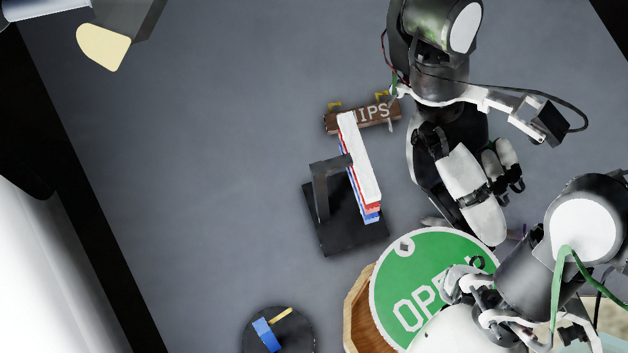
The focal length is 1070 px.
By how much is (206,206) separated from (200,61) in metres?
0.170

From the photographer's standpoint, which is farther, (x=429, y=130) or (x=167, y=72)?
(x=167, y=72)

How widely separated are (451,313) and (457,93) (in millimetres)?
252

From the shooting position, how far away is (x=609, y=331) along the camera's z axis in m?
1.119

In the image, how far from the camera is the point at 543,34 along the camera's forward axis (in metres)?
1.214

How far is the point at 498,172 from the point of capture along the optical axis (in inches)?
42.59

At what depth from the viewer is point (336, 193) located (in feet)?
3.822

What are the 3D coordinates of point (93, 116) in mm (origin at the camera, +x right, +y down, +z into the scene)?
(-249, -68, 1208)

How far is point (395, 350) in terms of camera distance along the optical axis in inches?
43.27

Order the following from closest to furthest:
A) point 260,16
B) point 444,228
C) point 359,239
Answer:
point 444,228 → point 359,239 → point 260,16

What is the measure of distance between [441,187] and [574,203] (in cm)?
35.5

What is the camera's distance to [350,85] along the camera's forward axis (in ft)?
3.958

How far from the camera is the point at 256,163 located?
1186 millimetres

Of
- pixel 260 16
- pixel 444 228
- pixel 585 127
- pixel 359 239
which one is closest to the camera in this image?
pixel 585 127

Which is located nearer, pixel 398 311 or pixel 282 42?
pixel 398 311

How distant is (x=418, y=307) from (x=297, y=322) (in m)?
0.143

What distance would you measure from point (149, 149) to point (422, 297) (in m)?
0.355

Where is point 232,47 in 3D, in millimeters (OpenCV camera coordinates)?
(-93, -148, 1224)

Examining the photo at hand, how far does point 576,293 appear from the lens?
35.27 inches

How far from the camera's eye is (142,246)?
3.827ft

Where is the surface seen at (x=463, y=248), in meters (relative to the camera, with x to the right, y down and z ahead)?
(0.150, 0.072, 1.069)

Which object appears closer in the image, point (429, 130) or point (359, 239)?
point (429, 130)

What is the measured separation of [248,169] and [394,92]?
0.216m
